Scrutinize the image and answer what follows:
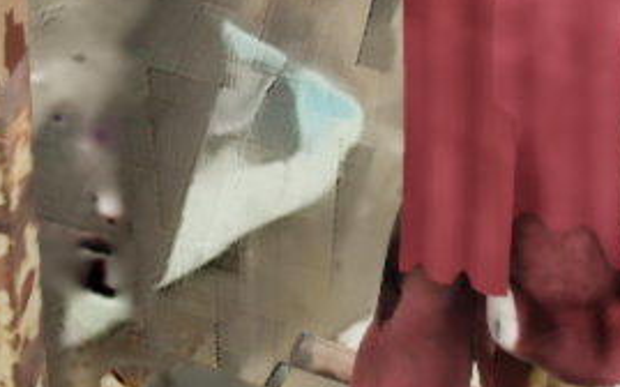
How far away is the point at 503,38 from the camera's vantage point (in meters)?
2.341

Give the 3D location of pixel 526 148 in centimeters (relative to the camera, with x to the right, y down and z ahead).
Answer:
(10.9, -2.3, 240.5)

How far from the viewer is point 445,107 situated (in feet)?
7.852

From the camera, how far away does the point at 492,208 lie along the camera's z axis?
2429 mm

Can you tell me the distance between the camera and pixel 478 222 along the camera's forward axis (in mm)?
2444

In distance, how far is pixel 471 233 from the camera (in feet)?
8.046

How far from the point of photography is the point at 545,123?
237.7cm

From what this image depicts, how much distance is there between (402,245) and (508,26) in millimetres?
178

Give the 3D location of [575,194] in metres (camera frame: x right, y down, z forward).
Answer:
(0.134, 0.001, 2.418)

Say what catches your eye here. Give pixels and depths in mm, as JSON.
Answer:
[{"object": "red cloth", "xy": [538, 44], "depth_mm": 2340}]

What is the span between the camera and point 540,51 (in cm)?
234.1

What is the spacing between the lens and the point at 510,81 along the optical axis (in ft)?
7.758

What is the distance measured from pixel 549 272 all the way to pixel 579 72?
150mm

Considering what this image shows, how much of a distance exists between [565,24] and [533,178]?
0.411 ft

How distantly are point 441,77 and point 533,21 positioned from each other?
0.068 metres
